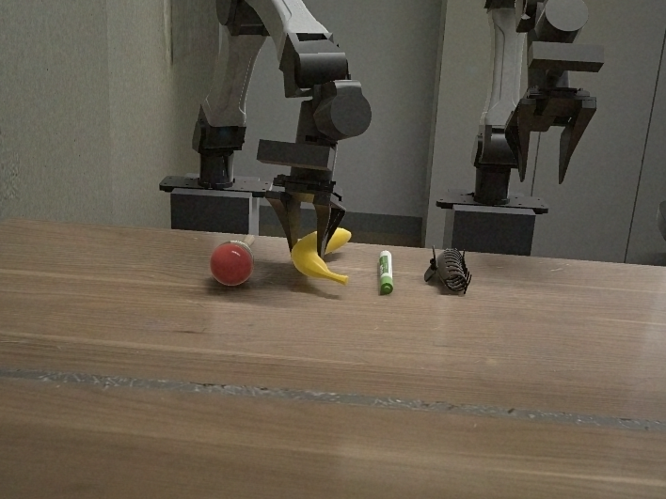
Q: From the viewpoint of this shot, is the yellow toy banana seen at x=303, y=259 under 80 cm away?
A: No.
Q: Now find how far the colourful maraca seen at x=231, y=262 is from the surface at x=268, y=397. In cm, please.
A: Around 26.5 cm.
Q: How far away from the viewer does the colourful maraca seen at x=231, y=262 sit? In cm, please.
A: Around 105.2 cm.
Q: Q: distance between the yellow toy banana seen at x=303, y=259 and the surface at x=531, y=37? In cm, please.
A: Around 44.7 cm.
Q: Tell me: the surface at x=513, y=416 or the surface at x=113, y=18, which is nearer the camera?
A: The surface at x=513, y=416.
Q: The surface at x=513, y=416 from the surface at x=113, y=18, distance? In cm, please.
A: Around 192.6 cm.
